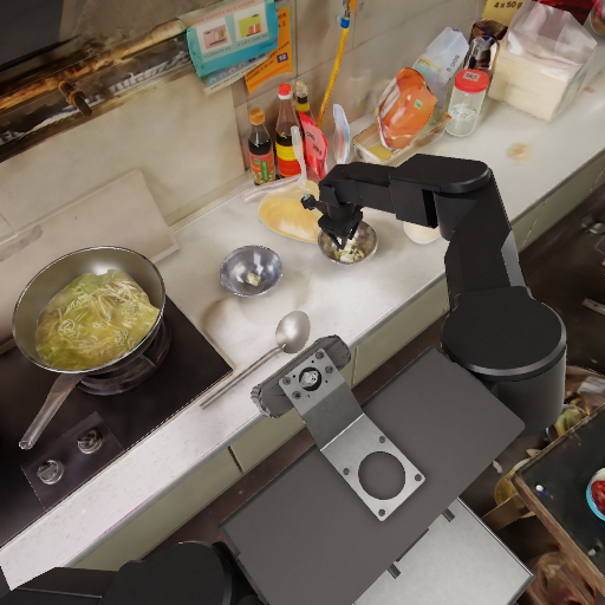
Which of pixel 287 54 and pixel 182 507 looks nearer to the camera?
pixel 287 54

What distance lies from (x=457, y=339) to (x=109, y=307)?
0.78 meters

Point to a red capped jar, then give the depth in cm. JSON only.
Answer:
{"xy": [466, 106], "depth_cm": 138.2}

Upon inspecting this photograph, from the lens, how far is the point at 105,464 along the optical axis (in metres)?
0.95

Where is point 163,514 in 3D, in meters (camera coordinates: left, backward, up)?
(0.389, -1.363, -0.594)

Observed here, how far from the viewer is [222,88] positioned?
1136 mm

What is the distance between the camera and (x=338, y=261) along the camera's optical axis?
1.16 m

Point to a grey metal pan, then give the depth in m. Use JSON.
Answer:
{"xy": [39, 316], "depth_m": 1.022}

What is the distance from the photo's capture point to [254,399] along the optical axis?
0.42 meters

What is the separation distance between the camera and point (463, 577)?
1.543 feet

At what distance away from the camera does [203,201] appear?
1327 mm

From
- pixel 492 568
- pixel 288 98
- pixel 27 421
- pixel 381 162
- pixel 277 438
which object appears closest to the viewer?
pixel 492 568

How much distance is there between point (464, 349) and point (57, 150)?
0.89 metres

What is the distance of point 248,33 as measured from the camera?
1.05m

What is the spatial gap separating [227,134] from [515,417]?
3.376 feet

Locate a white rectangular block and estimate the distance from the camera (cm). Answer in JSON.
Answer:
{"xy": [548, 65], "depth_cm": 140.5}

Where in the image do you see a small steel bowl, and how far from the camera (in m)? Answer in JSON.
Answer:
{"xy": [258, 255], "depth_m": 1.188}

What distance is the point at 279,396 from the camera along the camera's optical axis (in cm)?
41.2

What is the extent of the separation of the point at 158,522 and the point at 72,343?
67.2 cm

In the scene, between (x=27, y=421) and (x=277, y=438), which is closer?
(x=27, y=421)

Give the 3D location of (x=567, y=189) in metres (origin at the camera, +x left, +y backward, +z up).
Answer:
(-1.044, -1.914, 0.444)

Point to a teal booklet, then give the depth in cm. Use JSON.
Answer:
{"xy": [234, 54], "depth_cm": 106.8}
